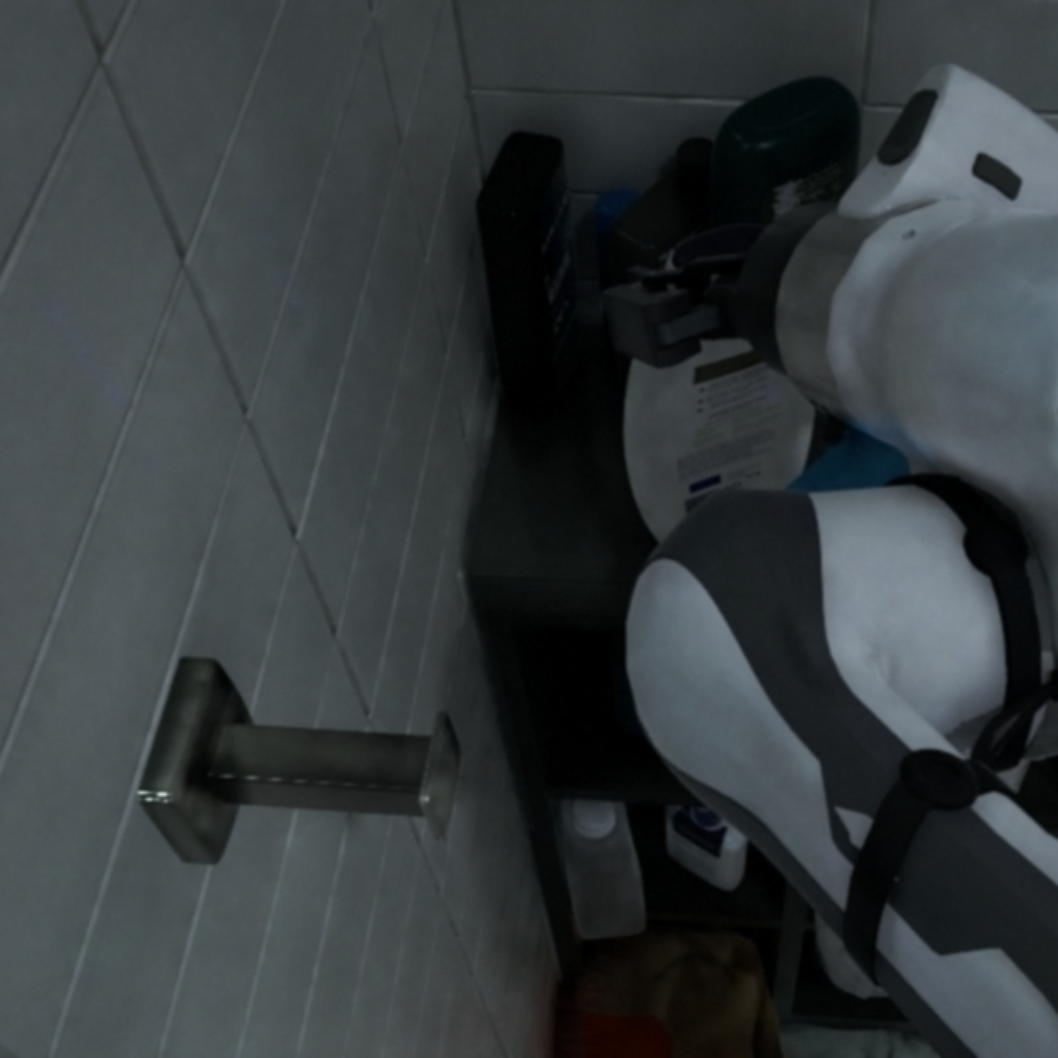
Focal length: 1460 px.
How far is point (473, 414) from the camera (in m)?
0.900
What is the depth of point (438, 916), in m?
0.867
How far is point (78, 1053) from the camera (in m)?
0.400
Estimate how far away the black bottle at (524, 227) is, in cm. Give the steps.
Actual size: about 15.9 cm
Endpoints: (515, 132), (542, 393)
Size in the image = sqrt((542 - 515)^2 + (393 - 132)^2) = 262 px
Depth = focal length * actual size / size in the image = 1460 * 15.9 / 262 = 88.6 cm
